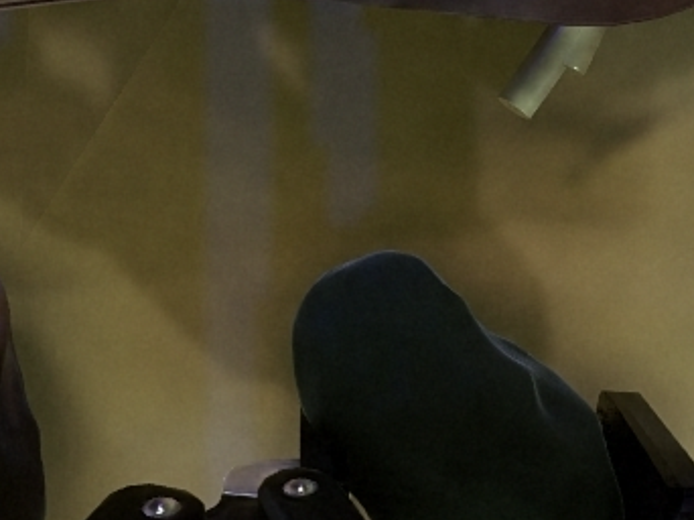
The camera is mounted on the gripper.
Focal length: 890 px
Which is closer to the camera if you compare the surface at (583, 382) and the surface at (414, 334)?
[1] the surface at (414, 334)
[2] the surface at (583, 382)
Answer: 1
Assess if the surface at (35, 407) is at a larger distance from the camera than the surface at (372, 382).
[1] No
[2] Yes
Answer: 2
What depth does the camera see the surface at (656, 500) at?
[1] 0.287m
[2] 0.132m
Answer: 2
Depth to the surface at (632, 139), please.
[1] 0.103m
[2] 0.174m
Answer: 2
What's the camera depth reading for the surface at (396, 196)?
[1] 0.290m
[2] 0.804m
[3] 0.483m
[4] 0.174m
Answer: 4
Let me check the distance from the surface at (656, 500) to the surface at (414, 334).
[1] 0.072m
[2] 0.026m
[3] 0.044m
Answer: 3
